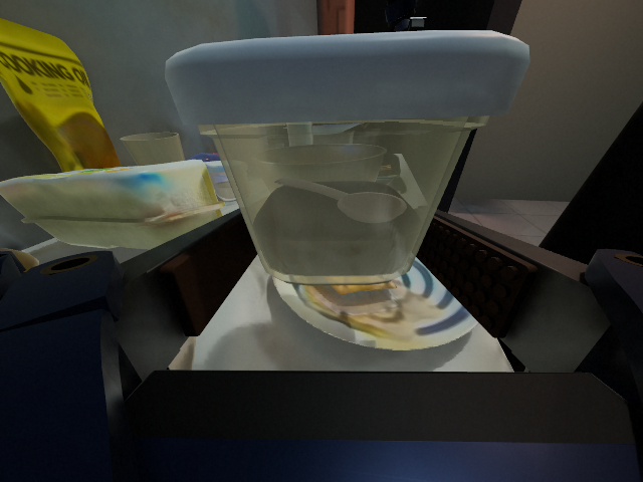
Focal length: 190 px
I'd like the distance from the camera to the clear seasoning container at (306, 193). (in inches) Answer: The camera is 1.9 inches from the clear seasoning container at (306, 193).
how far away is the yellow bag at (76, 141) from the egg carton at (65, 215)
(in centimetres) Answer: roughly 14.6 centimetres
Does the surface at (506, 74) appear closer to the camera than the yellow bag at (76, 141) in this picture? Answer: yep
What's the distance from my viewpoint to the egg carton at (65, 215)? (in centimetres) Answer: Roughly 21.1 centimetres from the viewpoint.
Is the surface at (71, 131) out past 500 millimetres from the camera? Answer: nope
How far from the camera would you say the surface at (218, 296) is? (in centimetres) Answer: It's roughly 5.6 centimetres from the lens.
